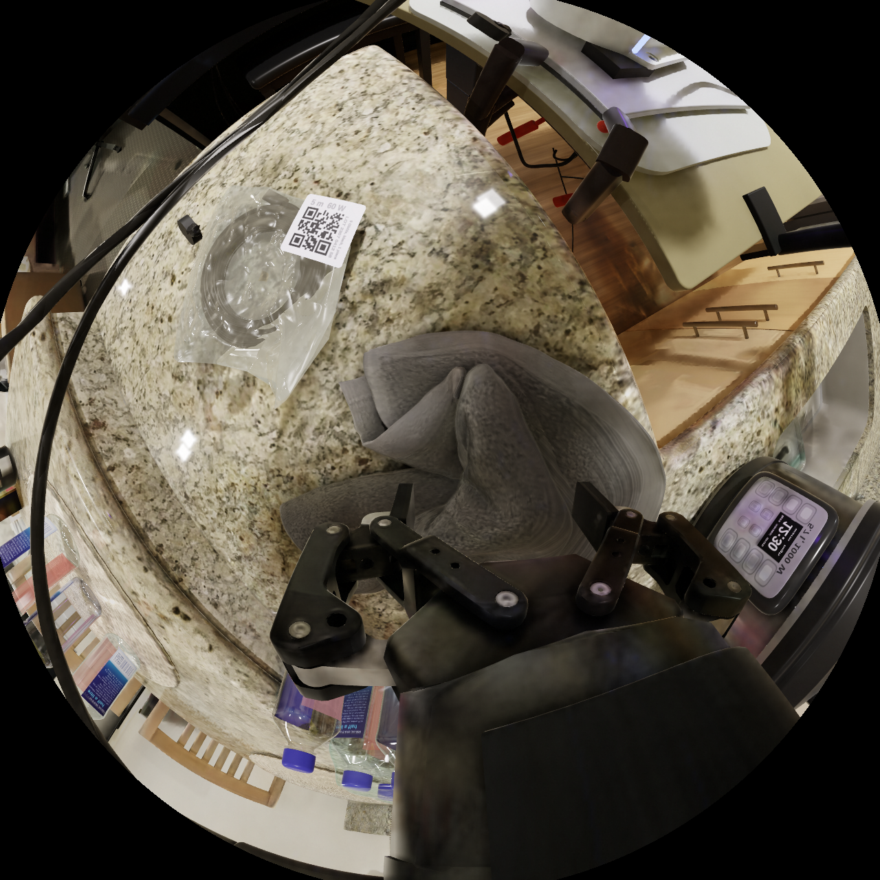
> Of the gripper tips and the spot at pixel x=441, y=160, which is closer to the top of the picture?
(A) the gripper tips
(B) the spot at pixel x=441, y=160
B
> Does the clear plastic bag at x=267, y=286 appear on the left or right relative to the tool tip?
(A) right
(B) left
B
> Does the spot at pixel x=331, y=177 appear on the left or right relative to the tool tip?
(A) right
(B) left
B
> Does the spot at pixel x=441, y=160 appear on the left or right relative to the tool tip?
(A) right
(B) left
B
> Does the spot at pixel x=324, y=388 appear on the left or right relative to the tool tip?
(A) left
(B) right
A
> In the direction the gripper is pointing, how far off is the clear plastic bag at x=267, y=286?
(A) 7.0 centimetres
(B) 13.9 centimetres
A
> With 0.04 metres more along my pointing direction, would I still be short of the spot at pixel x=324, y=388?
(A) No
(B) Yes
B
